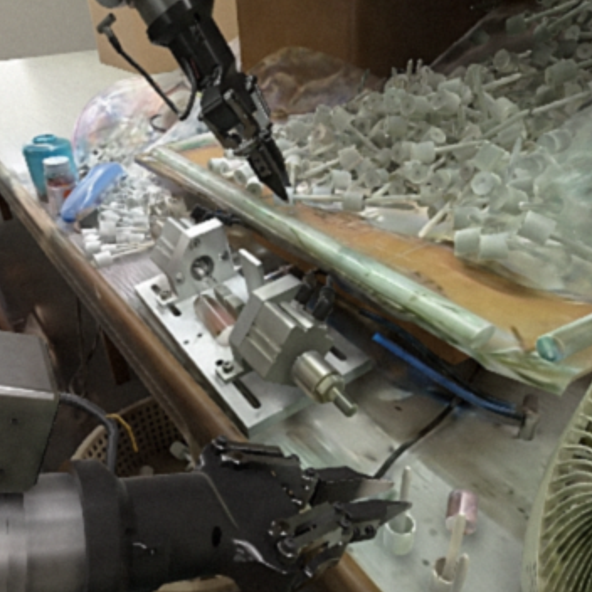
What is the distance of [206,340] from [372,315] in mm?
167

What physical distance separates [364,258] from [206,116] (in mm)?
201

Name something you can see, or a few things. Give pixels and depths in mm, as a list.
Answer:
- silver metal fixture [253, 322]: 476 mm

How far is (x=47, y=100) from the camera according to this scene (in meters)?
1.808

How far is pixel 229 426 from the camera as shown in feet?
1.508

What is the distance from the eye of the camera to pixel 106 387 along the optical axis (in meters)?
1.626

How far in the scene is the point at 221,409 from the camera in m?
0.494

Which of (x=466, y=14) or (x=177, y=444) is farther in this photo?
(x=466, y=14)

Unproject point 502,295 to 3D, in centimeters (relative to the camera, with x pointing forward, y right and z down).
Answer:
(44.8, 15.9, 0.4)

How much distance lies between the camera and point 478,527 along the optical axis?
38.0 cm

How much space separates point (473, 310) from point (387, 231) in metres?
0.161

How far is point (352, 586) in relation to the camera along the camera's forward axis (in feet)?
1.086

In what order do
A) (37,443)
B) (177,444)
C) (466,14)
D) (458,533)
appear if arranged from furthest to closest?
(466,14) > (177,444) > (458,533) > (37,443)

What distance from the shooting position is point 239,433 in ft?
1.488

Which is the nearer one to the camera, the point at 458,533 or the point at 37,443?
the point at 37,443

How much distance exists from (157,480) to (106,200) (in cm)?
76.8

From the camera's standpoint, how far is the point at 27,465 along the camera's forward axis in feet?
0.571

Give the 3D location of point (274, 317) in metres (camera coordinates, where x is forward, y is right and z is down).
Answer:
(0.457, -0.019, 0.021)
